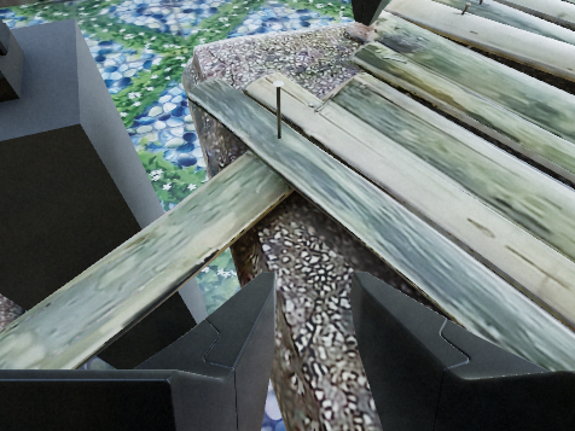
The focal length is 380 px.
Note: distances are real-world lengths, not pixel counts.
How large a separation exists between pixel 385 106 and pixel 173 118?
3.433 feet

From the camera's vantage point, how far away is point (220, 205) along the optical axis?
0.604 ft

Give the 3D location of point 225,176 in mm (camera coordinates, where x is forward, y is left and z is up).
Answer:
(196, 33, 20)

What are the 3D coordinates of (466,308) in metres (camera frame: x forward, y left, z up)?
(0.140, -0.066, -0.034)

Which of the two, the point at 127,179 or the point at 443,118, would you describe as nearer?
the point at 443,118

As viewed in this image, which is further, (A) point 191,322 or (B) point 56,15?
(B) point 56,15

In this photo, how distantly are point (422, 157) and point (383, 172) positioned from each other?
22 mm

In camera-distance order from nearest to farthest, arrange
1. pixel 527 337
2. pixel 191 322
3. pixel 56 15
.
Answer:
1. pixel 527 337
2. pixel 191 322
3. pixel 56 15

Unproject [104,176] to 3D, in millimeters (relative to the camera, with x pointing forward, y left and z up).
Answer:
(281, 137, 29)

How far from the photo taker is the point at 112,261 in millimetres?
166

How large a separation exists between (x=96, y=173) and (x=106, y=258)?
0.13m

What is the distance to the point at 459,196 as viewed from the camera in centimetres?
16.9

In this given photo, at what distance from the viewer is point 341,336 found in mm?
160

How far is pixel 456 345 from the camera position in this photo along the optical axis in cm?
6.3

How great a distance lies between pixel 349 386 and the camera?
0.15 m

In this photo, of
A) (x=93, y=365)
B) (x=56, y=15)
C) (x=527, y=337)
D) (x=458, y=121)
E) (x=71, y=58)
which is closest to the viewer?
(x=527, y=337)

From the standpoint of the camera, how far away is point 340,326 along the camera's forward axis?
0.16 meters

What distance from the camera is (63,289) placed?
158 mm

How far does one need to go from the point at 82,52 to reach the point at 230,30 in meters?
1.27

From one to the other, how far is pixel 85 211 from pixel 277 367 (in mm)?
221

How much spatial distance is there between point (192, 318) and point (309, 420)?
40.9 cm

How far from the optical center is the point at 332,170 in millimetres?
180

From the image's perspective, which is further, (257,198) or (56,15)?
(56,15)
